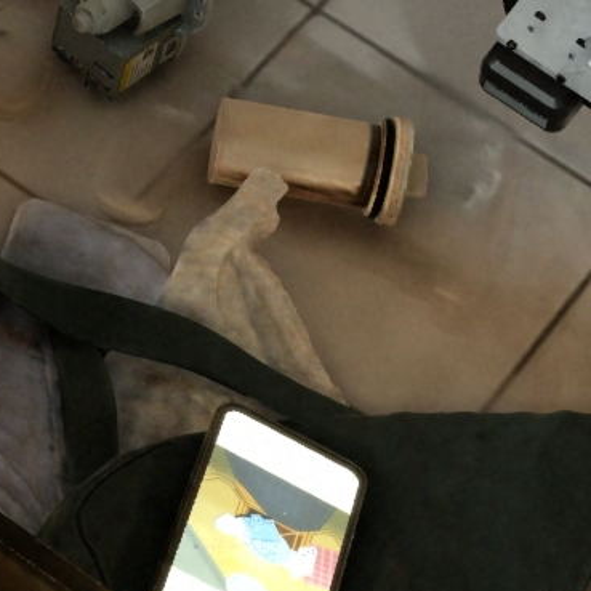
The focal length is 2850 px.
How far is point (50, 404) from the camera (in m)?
1.31
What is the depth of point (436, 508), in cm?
130.4
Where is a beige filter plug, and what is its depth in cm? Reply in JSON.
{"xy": [325, 175], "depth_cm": 140.0}
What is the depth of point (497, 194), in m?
1.46
